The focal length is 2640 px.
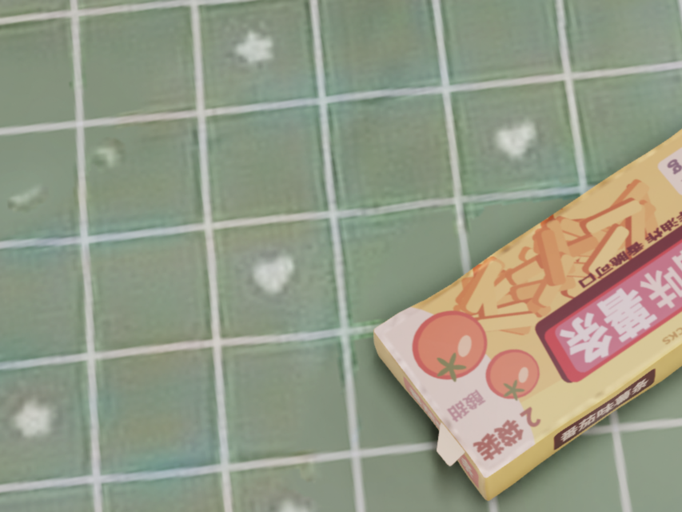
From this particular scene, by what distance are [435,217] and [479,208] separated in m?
0.017

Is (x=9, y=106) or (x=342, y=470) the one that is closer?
(x=342, y=470)

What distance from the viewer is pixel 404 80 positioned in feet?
3.380

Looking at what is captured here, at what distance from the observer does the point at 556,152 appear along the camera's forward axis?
39.92 inches

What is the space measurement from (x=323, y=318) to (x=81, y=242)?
99mm

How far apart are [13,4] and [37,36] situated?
0.70 inches

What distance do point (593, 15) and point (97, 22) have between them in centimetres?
19.6

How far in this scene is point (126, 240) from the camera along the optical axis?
1.011 metres

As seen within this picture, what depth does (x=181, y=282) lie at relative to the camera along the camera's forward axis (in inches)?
39.48

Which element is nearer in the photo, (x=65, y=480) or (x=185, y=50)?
(x=65, y=480)

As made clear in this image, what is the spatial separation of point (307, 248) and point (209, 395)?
0.226ft

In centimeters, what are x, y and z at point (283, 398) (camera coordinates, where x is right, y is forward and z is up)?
(-2.1, 98.2, -5.3)

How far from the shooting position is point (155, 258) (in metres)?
1.008

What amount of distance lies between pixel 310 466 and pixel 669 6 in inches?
9.18

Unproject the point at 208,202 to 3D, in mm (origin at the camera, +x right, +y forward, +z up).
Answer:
(-51, 1015, 20)

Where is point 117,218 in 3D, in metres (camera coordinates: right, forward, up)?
(-0.086, 1.015, 0.014)

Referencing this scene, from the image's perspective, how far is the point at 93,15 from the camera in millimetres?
1050

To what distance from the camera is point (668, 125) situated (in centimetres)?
101.5

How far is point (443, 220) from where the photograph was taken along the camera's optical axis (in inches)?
39.60

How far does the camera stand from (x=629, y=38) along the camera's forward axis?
1.031 metres
